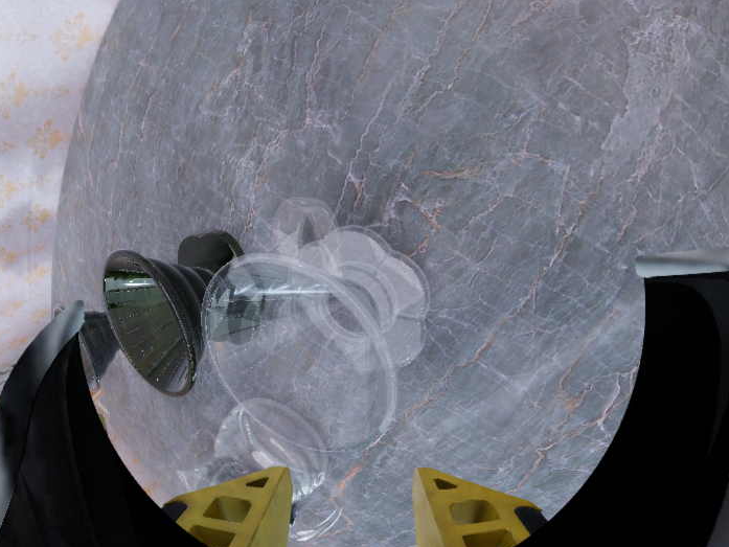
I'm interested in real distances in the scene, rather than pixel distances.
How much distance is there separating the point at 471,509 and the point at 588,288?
0.141 m

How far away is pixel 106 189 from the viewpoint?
1.030ft

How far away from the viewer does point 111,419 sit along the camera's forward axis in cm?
55.4

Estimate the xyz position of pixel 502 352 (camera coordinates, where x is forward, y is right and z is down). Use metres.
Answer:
(0.198, 0.082, 0.047)

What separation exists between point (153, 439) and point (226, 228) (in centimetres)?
44.7

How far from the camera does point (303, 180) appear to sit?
8.47 inches

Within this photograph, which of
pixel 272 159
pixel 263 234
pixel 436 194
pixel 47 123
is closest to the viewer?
pixel 436 194

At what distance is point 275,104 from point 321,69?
0.126ft

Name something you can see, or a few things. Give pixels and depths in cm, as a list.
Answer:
- dark green dripper [158, 342]: 23.9 cm
- clear dripper [291, 333]: 20.3 cm

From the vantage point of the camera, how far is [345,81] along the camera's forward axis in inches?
7.27

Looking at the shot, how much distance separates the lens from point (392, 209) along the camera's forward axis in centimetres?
19.9

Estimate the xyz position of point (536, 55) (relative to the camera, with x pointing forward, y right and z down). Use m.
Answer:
(0.142, 0.086, -0.109)

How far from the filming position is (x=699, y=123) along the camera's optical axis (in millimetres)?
114

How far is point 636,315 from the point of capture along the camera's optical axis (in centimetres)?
15.8

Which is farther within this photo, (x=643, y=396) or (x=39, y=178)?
(x=39, y=178)

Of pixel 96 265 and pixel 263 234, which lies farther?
pixel 96 265

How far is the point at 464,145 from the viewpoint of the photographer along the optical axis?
0.172 meters

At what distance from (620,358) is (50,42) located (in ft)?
1.833
